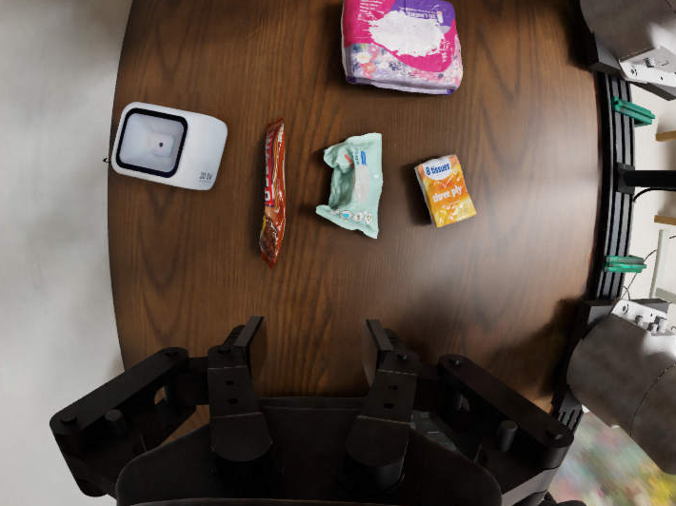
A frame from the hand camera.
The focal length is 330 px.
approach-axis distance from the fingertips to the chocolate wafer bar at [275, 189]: 224 millimetres
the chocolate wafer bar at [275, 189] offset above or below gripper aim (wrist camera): up 77 millimetres
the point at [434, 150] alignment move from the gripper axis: right 142 millimetres / up 128 millimetres
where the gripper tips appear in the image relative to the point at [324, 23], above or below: below
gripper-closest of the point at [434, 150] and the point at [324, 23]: the point at [434, 150]
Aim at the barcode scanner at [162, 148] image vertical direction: up
